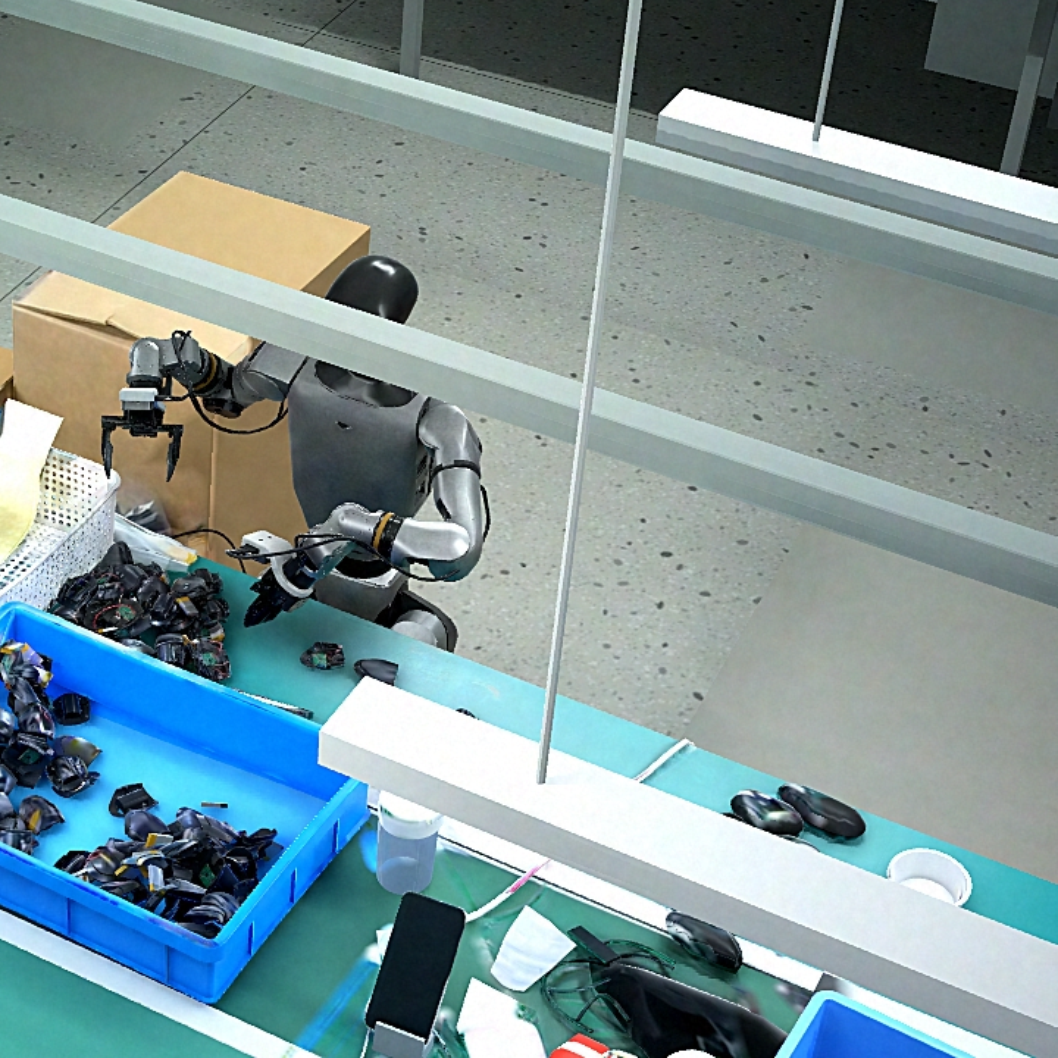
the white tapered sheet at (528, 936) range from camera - 2.99m.
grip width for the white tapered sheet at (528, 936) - 0.07m.
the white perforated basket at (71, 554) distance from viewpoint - 3.46m.
